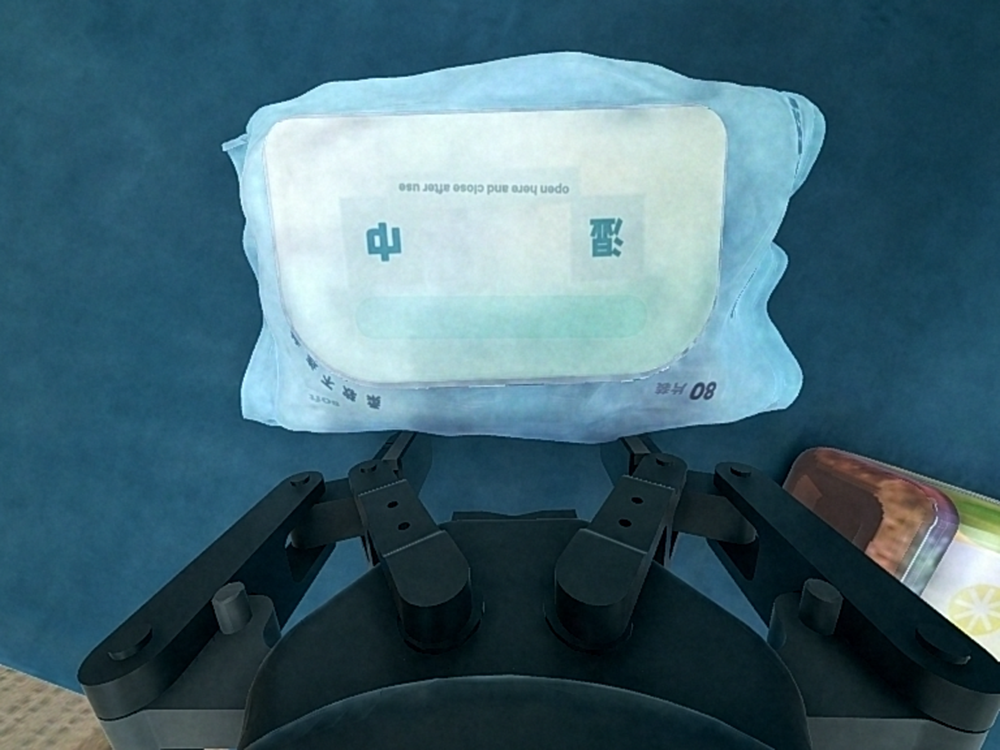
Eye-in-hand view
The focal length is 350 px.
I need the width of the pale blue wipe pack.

About 10.4 cm across.

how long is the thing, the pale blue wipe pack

16.6 cm.

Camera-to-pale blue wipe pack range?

Around 8.8 cm.

